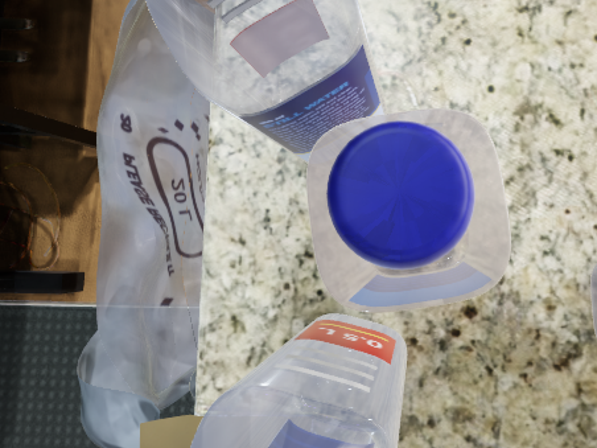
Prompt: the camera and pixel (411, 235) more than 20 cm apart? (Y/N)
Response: N

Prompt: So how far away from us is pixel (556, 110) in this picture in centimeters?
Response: about 22.4 cm

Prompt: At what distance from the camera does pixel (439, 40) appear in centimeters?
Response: about 24.7 cm

